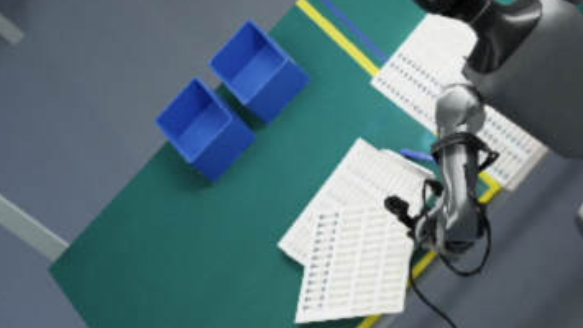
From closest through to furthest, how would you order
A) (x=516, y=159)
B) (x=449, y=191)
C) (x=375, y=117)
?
(x=449, y=191) < (x=516, y=159) < (x=375, y=117)

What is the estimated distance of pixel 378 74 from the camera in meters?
4.74

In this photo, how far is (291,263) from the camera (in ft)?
15.23

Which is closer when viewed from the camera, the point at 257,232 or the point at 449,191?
the point at 449,191

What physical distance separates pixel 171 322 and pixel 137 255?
0.20 metres

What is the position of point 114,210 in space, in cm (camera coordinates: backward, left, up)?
(-501.1, 34.3, -9.0)

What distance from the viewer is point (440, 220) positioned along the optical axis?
4.08 metres

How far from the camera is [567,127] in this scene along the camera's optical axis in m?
4.15

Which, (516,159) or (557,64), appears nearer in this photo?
(557,64)

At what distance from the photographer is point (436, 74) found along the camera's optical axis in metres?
4.65

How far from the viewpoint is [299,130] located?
189.12 inches

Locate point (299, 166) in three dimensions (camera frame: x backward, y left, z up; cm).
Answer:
(-475.5, -1.5, -0.5)

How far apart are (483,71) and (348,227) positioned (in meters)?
0.55

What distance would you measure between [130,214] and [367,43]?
22.68 inches

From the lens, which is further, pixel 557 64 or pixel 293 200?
pixel 293 200

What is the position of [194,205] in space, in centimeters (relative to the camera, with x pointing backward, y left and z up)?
(-487.7, 18.2, -7.9)

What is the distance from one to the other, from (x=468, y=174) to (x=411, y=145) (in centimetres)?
53.3

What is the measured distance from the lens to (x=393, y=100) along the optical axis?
468.1 centimetres

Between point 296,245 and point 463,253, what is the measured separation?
0.55 metres

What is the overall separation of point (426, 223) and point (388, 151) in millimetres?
349

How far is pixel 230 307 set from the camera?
4.68 meters

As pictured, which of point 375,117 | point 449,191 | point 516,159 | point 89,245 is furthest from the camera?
point 89,245

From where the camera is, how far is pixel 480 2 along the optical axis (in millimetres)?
4094
